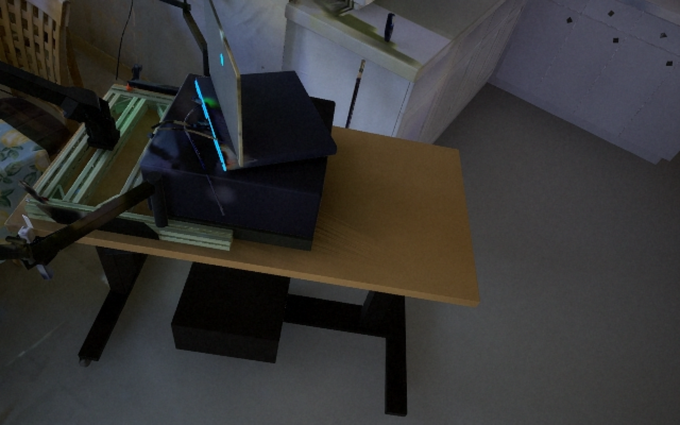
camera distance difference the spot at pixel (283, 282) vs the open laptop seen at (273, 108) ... 0.53 m
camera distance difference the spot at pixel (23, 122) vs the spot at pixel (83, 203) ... 0.61 m
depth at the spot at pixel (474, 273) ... 1.24 m
